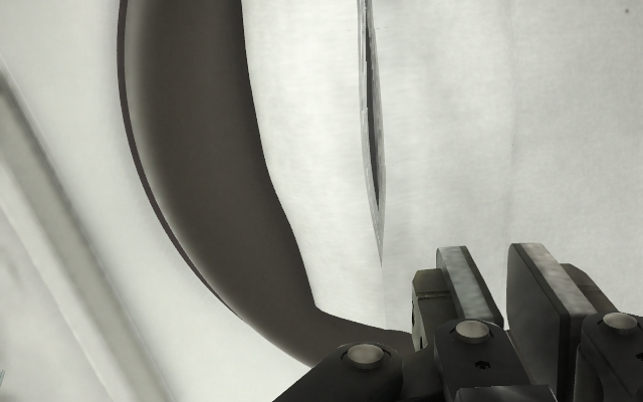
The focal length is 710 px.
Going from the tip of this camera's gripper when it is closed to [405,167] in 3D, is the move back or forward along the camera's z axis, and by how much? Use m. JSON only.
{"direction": "forward", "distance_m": 0.049}

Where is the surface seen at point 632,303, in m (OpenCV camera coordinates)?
(0.108, 0.035, 0.245)

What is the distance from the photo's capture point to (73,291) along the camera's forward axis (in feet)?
1.041

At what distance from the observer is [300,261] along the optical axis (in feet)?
0.874

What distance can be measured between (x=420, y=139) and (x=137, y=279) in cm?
19.1

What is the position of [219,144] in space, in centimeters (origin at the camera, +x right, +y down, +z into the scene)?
(-3.6, -2.0, 25.0)

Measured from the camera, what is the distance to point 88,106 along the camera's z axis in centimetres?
31.2

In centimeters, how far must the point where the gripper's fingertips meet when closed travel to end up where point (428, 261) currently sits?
6.8

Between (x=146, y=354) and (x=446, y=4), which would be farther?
(x=146, y=354)

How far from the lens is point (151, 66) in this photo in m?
0.250

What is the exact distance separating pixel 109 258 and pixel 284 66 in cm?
17.5

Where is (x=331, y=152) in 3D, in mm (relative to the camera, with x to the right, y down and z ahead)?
(3, -15, 212)

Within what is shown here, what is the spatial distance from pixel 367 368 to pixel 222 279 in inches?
6.71

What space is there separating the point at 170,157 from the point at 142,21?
0.050 m

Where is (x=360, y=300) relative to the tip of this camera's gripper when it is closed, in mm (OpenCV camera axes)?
(-25, 14, 77)

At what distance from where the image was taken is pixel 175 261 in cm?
34.5

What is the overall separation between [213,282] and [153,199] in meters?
0.054

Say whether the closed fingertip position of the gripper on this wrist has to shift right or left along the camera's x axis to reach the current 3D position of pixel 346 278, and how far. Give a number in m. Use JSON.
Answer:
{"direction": "left", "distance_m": 0.030}

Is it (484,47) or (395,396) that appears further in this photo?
(484,47)

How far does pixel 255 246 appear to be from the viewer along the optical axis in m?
0.263

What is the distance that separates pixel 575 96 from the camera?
217 mm

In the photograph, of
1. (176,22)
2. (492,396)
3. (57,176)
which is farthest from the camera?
(57,176)

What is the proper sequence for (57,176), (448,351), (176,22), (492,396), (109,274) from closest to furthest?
1. (492,396)
2. (448,351)
3. (176,22)
4. (57,176)
5. (109,274)

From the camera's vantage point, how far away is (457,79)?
21.0 centimetres

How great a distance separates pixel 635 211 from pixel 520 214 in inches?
1.49

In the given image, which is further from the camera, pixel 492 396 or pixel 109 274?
pixel 109 274

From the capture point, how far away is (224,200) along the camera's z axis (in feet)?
0.844
